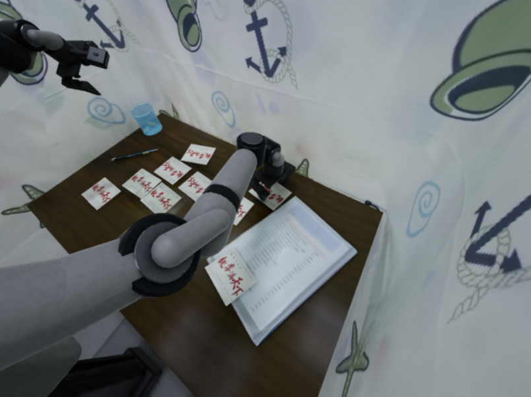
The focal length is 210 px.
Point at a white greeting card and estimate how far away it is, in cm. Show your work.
Location: (225, 278)
Edges: (218, 258), (241, 294)
Span in pixels = √((241 − 218)² + (294 − 258)²) = 43 px
Real span ≈ 10.6 cm
Distance = focal length × real span / span in pixels = 210 × 10.6 / 43 = 51.8 cm
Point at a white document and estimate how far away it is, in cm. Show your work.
Location: (296, 242)
Edges: (244, 231), (307, 299)
Span in pixels = √((307 − 244)² + (299 − 231)²) = 93 px
Real span ≈ 22.7 cm
Distance = focal length × real span / span in pixels = 210 × 22.7 / 93 = 51.3 cm
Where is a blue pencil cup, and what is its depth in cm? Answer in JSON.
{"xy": [147, 119], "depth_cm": 81.9}
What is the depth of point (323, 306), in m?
0.48
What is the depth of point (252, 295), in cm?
49.6
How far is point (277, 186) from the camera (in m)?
0.68
